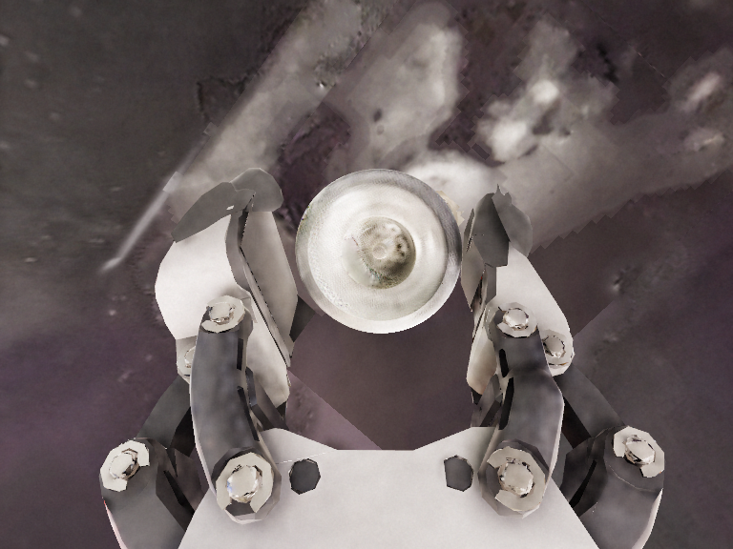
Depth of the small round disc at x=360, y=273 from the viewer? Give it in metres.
0.144 metres
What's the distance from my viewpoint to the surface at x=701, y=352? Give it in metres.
0.191 metres
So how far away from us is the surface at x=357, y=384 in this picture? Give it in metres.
0.231 metres
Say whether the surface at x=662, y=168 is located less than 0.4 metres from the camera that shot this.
yes
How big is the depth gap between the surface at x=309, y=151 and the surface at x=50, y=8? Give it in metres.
0.076 metres
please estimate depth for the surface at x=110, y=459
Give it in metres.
0.076 metres
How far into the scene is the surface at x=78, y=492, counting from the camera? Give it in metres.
0.183 metres
